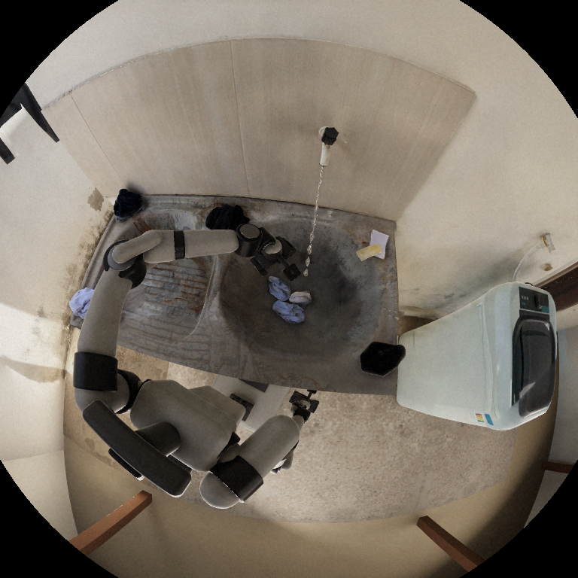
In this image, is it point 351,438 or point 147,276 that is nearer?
point 147,276

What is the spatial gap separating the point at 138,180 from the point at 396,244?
1.103 m

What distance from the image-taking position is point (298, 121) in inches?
18.51

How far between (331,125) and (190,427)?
0.714 meters

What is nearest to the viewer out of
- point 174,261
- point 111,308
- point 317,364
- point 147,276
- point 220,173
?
point 111,308

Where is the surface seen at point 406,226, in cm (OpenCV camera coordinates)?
(45.5, -24.3, 79.1)

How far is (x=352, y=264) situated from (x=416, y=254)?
1.256ft

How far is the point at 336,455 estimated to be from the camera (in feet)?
4.588

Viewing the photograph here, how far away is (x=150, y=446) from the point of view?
0.699ft

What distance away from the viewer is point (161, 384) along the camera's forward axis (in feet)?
1.216

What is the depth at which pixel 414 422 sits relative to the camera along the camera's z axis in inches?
58.14

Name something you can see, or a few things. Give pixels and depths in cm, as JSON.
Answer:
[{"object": "lavender shirt", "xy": [86, 296], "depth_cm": 60.4}, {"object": "washing machine", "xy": [478, 384], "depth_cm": 70.8}, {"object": "black sock", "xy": [224, 218], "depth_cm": 76.3}]

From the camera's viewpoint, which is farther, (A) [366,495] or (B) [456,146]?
(A) [366,495]

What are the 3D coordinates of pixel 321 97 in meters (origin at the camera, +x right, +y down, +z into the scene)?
(0.074, -0.435, 0.395)

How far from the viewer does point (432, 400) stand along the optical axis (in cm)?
104.2

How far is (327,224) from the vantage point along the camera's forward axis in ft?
2.624

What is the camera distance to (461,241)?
784 millimetres

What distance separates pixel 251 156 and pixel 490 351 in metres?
1.145
